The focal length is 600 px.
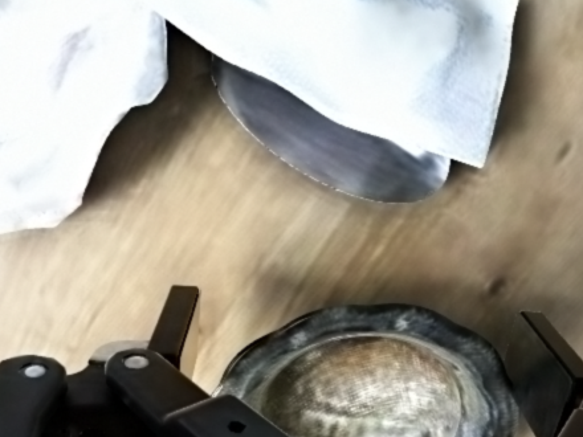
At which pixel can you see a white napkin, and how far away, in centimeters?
(0, 57), 14.9 centimeters

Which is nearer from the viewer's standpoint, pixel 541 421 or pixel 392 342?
pixel 541 421

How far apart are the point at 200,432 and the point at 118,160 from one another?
0.10 m

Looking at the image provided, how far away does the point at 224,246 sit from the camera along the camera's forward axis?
170mm

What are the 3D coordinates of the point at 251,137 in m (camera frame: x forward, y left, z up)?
(0.161, 0.011, 0.022)

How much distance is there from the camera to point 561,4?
151mm

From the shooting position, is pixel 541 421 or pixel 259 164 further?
pixel 259 164

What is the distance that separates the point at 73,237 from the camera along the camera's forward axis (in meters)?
0.17

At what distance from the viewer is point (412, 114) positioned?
0.14 metres

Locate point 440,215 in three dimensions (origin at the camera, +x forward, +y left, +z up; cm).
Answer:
(16.9, -4.3, 0.1)

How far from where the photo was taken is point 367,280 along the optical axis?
17.4 cm

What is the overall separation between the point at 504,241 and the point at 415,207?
3.0 cm

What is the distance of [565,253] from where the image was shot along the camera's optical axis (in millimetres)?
173

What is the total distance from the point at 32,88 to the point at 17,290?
64mm

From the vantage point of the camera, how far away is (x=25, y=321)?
0.18 m

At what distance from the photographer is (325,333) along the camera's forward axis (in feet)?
0.48

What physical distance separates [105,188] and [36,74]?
38mm
